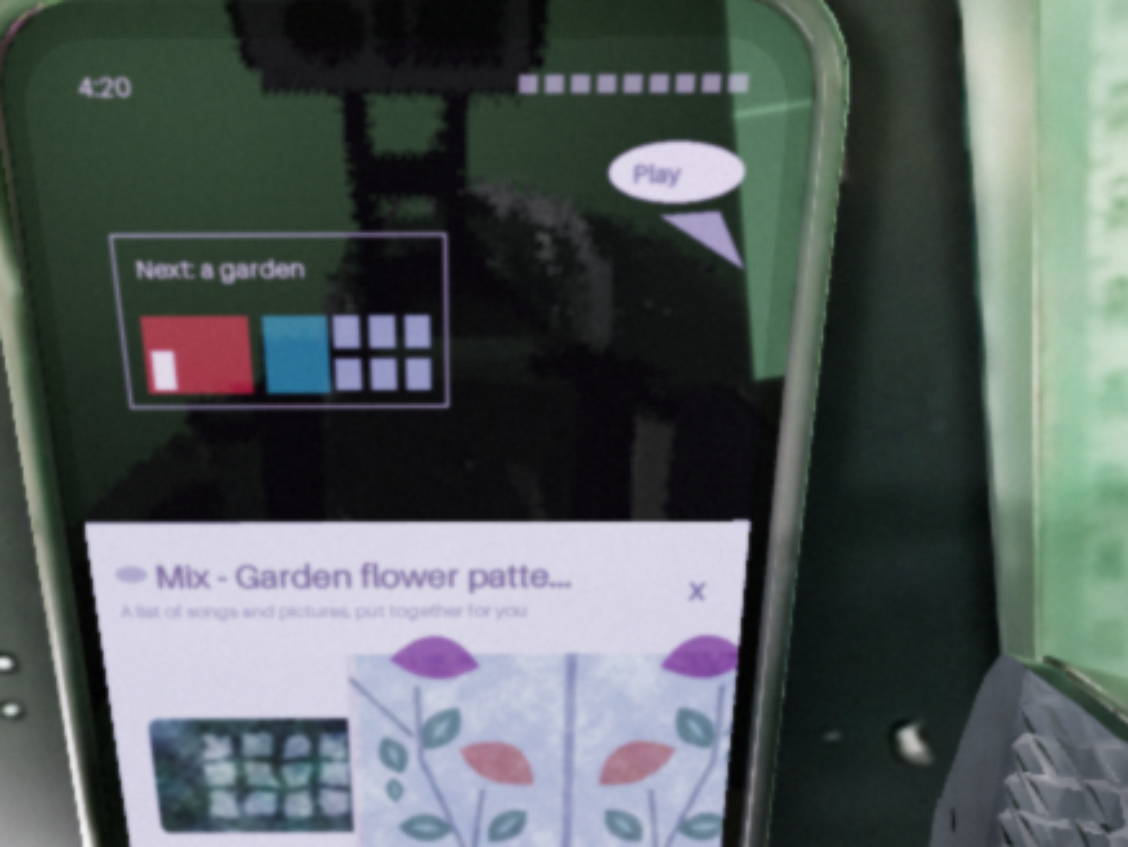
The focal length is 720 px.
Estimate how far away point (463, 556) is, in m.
0.074
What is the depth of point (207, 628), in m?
0.076
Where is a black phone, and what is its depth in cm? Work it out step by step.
Location: (409, 380)
Edges: (31, 521), (802, 521)
Span in pixels = 802 - 31 = 771 px
Physical span: about 7.7 cm
Distance from the camera = focal length * physical span / span in pixels = 720 * 7.7 / 771 = 7.2 cm
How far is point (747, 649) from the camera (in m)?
0.076
